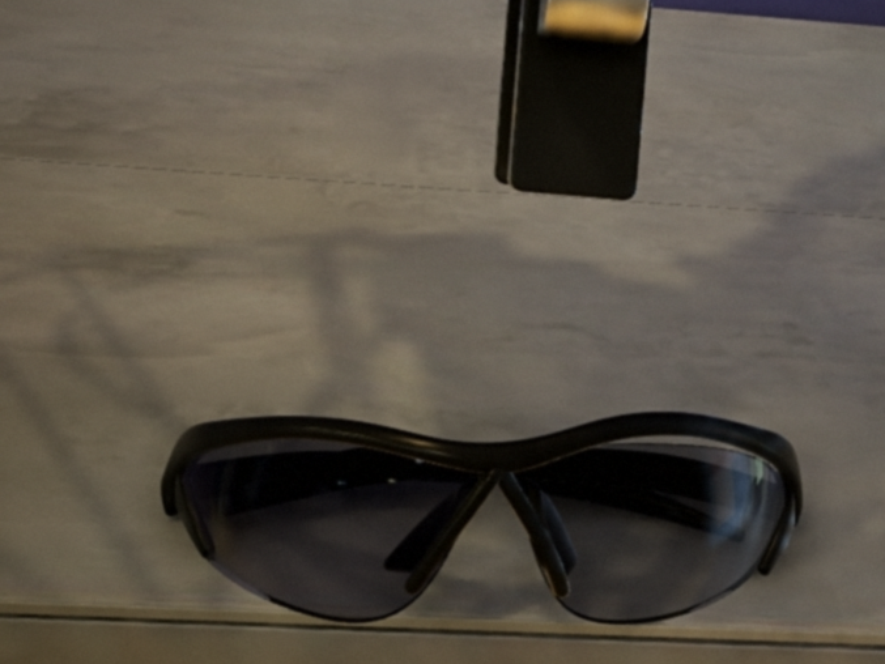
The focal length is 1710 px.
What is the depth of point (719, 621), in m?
0.352
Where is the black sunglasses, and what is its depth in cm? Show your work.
Position in the image: (655, 533)
Endpoints: (183, 522), (799, 516)
Apparent span = √((799 - 183)² + (522 - 516)²) = 616 px
Actual span ≈ 13.0 cm
Distance from the camera = focal length × actual span / apparent span = 1710 × 13.0 / 616 = 36.1 cm
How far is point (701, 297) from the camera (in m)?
0.491
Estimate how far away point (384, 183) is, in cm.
54.1
